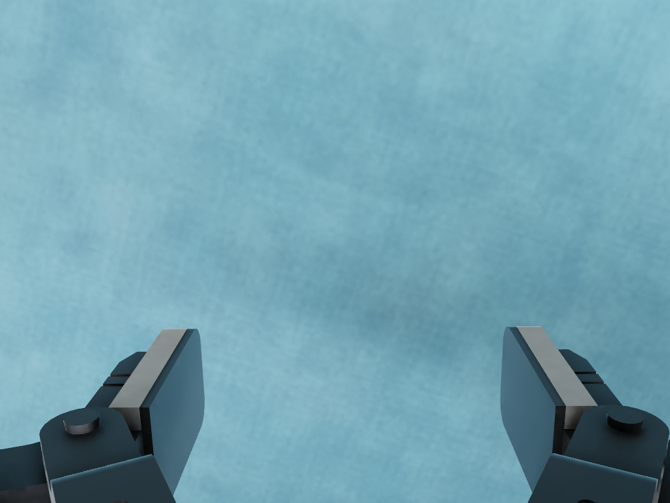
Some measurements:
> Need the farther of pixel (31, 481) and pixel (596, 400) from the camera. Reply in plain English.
It would be pixel (596, 400).
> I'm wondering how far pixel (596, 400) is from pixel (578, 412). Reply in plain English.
Estimated: 12 mm.
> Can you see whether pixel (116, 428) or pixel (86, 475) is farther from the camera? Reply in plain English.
Pixel (116, 428) is the more distant one.
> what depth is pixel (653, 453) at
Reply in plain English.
Roughly 97 mm.
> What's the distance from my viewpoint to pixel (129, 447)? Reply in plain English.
100 mm.
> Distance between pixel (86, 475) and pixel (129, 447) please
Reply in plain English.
~15 mm
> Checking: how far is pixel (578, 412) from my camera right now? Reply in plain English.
I'd say 112 mm.
